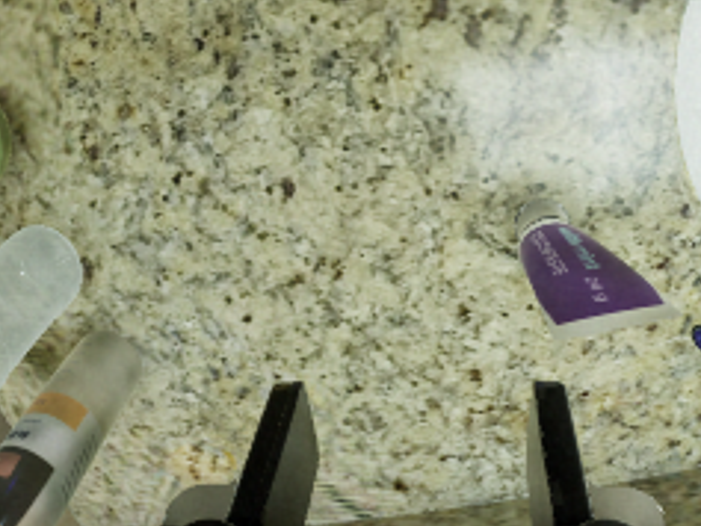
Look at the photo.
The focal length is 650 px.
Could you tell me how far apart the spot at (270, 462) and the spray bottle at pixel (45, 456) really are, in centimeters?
27.7 centimeters
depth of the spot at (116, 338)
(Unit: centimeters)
42.3 centimeters
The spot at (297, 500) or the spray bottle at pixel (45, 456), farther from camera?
the spray bottle at pixel (45, 456)
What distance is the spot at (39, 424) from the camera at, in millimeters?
337 millimeters
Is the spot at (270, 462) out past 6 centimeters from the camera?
yes
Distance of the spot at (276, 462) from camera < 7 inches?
yes
